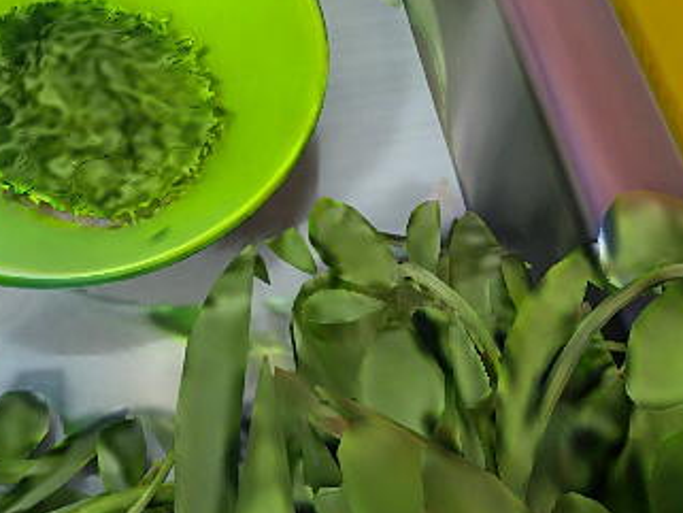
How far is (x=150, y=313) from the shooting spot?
29.5 cm

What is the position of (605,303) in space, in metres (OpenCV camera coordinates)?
(0.059, 0.009, 0.195)

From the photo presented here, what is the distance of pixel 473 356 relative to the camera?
0.713ft

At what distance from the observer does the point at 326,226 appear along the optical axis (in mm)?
257

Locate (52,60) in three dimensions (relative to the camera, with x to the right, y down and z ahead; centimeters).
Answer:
(-11.8, -8.0, 29.9)

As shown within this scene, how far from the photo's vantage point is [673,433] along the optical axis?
18.9 centimetres

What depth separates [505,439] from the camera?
197 millimetres

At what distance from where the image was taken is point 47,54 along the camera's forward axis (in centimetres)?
30.0

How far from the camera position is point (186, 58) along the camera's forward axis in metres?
0.32

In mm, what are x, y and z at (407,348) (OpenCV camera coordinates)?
(16, 23, 221)

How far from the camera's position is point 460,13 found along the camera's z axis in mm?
297

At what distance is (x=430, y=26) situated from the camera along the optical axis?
1.086ft
